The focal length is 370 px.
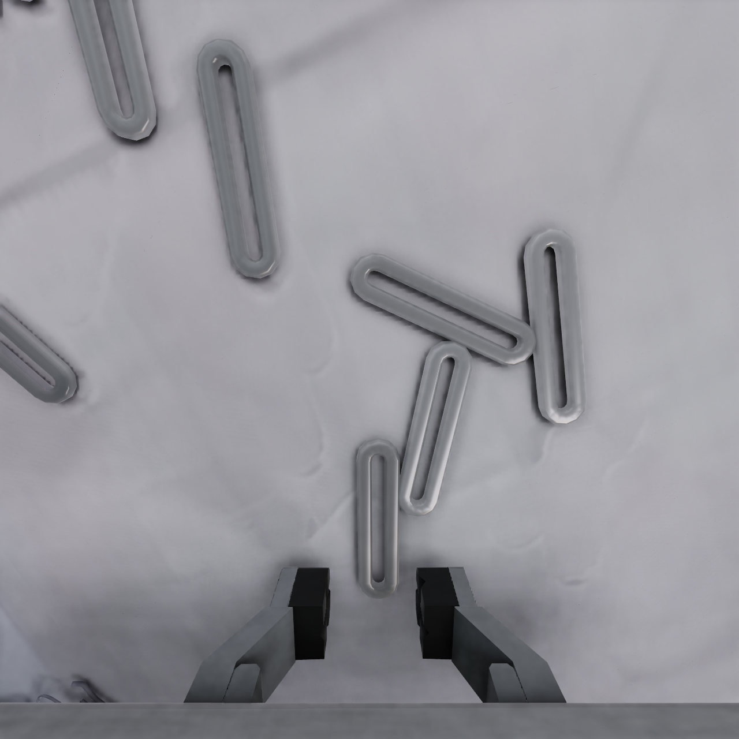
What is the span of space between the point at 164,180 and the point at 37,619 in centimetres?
16.3

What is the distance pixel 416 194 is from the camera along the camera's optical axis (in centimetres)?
10.7

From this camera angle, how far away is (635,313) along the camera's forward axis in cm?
11.4

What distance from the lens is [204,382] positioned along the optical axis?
0.119 meters

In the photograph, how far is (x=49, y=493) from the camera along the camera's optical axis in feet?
0.416

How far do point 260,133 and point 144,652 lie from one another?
185 mm

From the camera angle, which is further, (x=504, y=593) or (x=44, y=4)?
(x=504, y=593)

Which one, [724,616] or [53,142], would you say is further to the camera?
[724,616]

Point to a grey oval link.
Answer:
(536,250)

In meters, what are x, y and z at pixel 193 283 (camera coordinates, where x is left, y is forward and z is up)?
(0.053, 0.112, 0.026)

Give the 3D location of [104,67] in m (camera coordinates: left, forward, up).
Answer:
(0.067, 0.095, 0.076)

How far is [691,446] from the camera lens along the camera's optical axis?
124 millimetres

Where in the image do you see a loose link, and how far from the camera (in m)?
[68, 383], 0.115 m

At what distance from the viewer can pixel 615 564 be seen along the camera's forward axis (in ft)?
0.437

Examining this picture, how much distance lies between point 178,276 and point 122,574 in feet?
0.357

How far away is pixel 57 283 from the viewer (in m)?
0.112

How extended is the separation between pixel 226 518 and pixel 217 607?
0.037 m

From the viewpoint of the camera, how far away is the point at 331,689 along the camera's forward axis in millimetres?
145

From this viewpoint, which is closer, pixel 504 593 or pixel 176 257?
pixel 176 257
